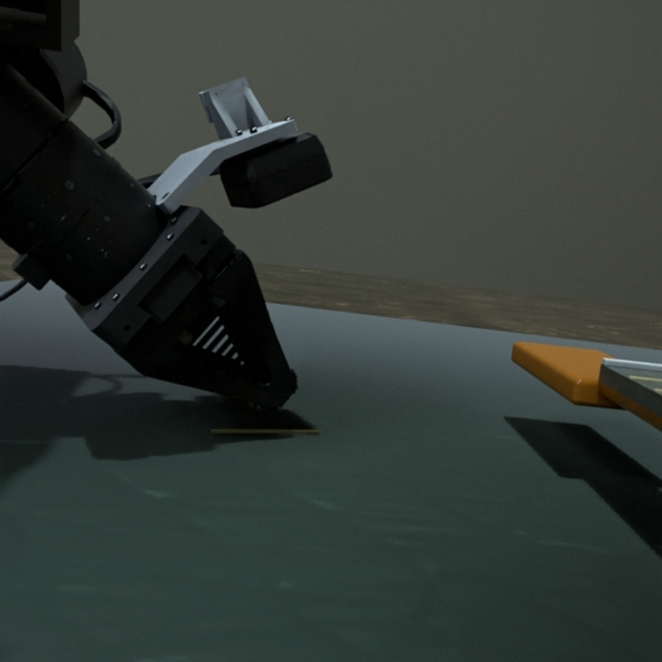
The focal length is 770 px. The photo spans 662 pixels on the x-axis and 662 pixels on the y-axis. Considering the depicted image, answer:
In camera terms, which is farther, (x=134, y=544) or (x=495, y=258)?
(x=495, y=258)

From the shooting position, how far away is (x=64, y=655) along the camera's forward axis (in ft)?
0.59

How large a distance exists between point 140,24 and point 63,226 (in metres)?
1.71

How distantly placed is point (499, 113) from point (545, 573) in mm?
1760

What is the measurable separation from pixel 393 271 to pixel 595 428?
1456 mm

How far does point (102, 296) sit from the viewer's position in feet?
1.06

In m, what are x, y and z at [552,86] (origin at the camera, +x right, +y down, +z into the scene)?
(0.538, -0.593, 1.865)

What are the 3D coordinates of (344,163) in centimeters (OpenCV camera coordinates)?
(3.2, -41.1, 188.1)

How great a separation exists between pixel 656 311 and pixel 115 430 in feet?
5.44

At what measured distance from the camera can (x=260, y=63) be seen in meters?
1.84

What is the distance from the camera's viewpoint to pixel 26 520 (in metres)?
0.25

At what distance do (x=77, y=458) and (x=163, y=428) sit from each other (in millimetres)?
61

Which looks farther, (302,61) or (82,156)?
(302,61)

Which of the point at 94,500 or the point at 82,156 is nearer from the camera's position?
the point at 94,500

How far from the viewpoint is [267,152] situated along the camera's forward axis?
1.089 ft

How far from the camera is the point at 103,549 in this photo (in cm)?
23.6

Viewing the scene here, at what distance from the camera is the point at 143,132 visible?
6.109ft

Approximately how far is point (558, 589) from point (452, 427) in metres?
0.20

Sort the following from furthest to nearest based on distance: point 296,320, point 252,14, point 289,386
point 252,14, point 296,320, point 289,386

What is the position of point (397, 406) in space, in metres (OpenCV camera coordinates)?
(0.041, 0.047, 0.475)

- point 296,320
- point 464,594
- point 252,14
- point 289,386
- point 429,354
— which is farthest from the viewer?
point 252,14

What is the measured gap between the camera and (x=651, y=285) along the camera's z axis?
1.94m

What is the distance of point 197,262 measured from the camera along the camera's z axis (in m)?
0.30
